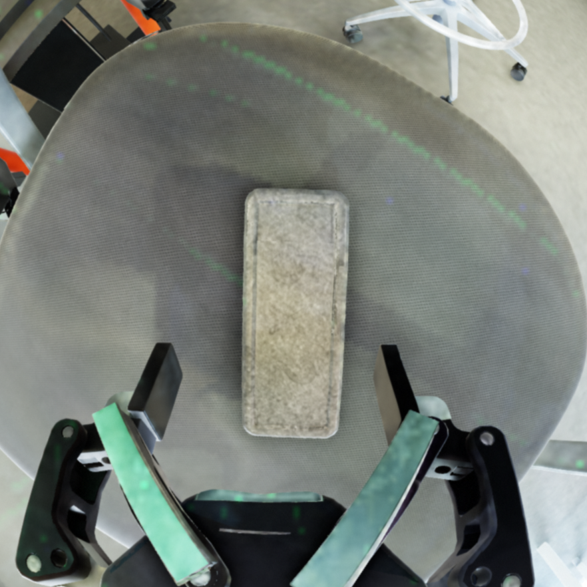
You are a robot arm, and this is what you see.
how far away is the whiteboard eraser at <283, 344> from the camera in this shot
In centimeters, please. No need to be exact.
16
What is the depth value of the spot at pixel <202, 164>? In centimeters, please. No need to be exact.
18
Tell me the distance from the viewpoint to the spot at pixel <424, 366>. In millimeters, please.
182
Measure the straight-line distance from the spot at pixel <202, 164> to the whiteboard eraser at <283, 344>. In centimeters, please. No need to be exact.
12
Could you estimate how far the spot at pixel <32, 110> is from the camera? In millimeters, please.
703
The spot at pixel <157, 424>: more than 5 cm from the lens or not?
Yes.
